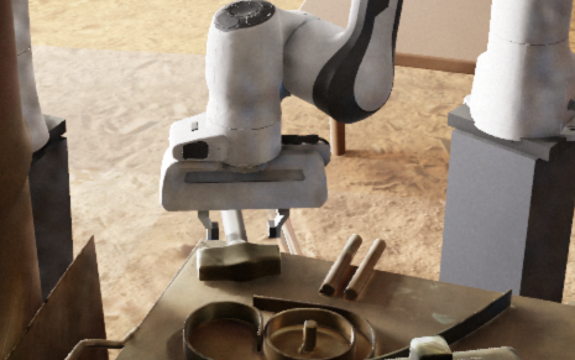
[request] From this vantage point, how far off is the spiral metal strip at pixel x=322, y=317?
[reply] About 1.61 metres.
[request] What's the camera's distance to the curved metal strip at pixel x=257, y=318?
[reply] About 1.60 metres.
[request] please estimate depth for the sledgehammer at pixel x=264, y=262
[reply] About 1.68 metres.
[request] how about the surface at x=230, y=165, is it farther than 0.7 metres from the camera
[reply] Yes.
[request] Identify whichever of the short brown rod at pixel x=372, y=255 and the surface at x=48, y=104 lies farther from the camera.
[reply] The surface at x=48, y=104.
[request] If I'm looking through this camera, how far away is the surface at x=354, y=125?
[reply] About 2.96 metres.
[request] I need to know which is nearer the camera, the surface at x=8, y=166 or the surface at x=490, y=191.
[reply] The surface at x=8, y=166.
